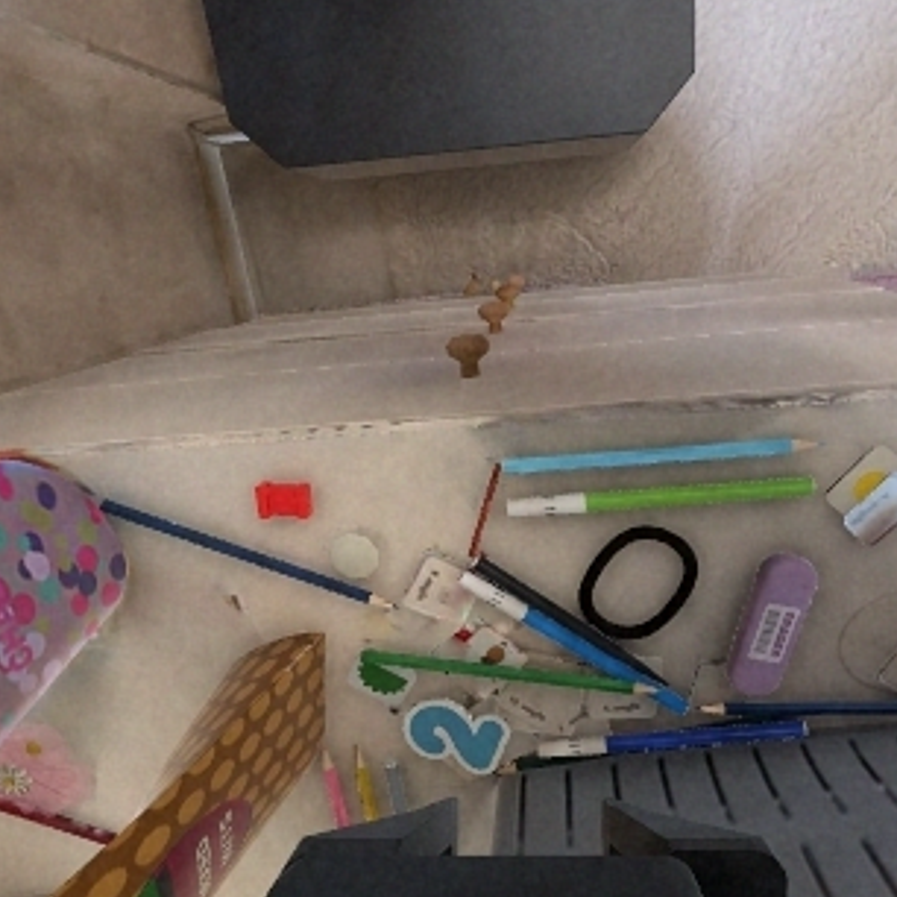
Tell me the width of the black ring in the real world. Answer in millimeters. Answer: 55
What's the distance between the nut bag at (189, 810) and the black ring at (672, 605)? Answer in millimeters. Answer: 246
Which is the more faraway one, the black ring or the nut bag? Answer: black ring
